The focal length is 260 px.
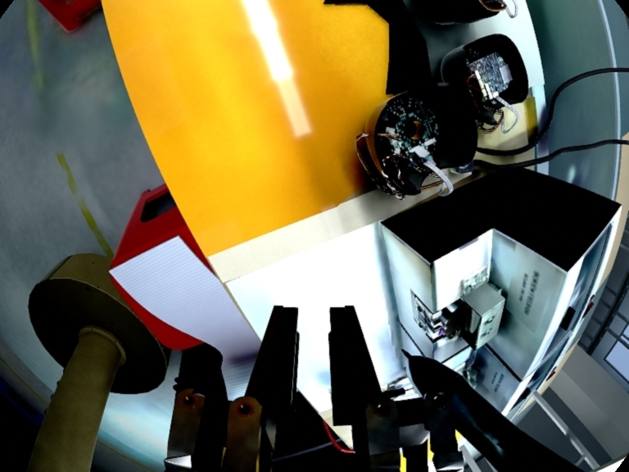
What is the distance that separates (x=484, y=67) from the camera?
0.524ft

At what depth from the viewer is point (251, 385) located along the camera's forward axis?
0.083m

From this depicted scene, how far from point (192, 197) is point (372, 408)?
18.1 cm

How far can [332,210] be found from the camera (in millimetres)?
217

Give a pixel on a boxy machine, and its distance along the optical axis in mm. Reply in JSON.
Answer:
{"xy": [497, 275], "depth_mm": 174}

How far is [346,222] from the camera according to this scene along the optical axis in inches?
8.83

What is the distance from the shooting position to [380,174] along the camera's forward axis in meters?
0.214

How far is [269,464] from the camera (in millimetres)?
72

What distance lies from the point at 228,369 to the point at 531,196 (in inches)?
28.16

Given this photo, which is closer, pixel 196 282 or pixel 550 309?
pixel 550 309

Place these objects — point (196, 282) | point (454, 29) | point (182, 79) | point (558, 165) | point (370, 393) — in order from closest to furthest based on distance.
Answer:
point (370, 393), point (182, 79), point (454, 29), point (558, 165), point (196, 282)

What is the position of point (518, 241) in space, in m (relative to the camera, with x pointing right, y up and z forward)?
(0.139, -0.004, 0.141)

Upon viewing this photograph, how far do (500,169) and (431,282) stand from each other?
0.168m

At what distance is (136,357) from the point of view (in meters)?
0.675

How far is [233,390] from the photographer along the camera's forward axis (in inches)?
23.59

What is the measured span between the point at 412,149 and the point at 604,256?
19.4 cm

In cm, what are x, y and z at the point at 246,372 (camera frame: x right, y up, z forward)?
(-17.4, -35.1, 60.0)
